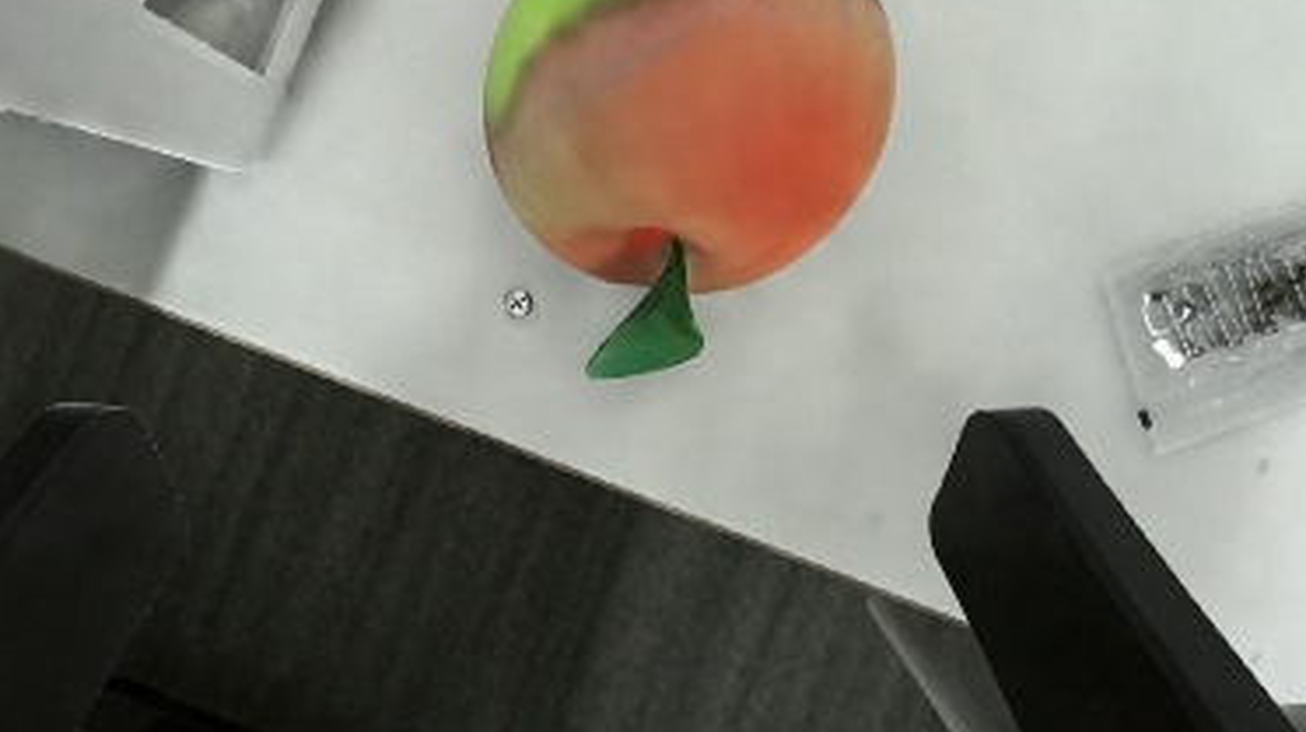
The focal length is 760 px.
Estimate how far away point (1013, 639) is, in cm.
6.9
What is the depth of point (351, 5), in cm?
18.5
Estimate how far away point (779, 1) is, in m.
0.112
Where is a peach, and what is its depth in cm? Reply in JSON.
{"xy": [709, 33], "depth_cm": 11.0}
